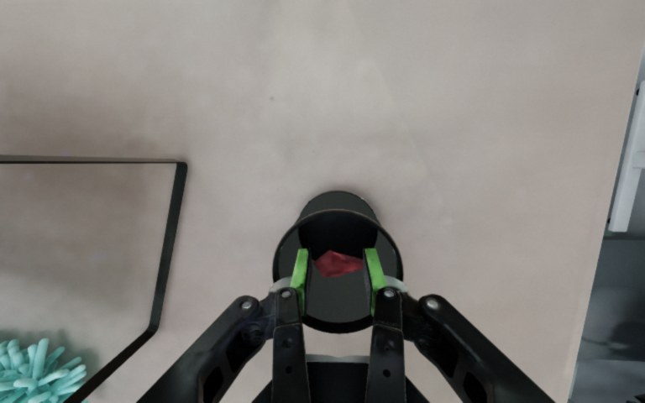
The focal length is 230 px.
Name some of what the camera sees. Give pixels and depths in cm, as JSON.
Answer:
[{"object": "red paper scrap", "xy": [342, 267], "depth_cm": 16.4}]

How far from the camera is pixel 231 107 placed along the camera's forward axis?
8.59 inches

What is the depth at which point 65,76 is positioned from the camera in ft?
0.736

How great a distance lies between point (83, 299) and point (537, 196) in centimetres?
50.3

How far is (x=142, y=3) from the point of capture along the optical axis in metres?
0.208

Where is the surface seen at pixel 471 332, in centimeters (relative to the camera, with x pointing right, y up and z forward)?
(5.9, -5.2, 9.0)

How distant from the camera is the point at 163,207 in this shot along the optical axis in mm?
241

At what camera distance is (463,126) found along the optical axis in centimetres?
20.7

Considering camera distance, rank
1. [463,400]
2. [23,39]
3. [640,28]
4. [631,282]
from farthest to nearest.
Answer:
1. [631,282]
2. [23,39]
3. [640,28]
4. [463,400]

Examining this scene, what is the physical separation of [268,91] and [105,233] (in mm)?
239

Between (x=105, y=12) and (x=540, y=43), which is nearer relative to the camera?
(x=540, y=43)

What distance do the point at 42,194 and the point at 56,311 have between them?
145mm

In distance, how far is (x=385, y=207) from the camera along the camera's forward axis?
0.224 metres

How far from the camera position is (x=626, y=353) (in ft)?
3.273

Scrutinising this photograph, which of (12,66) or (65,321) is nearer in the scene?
(12,66)

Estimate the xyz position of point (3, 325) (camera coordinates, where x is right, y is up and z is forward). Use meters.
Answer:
(-0.399, -0.155, 0.283)

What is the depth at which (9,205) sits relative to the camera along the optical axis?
253 mm

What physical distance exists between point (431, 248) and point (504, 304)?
9.8 centimetres
